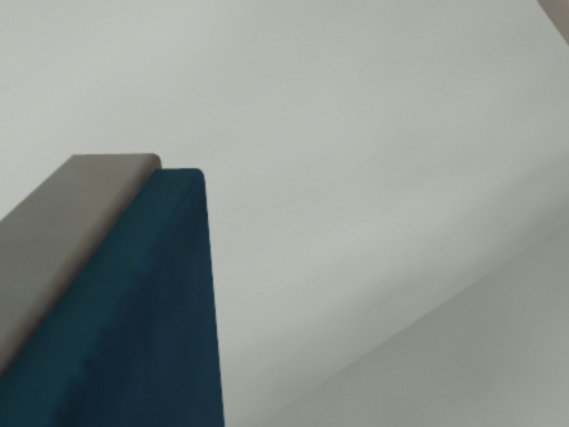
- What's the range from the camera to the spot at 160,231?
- Approximately 6.9 cm.
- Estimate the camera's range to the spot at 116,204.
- Approximately 7.3 cm.
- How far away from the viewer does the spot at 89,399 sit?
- Approximately 5.3 cm.
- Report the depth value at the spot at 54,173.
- Approximately 7.9 cm.
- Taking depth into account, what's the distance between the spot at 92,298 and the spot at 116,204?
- Approximately 1.4 cm.
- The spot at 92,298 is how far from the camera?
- Approximately 6.0 cm.
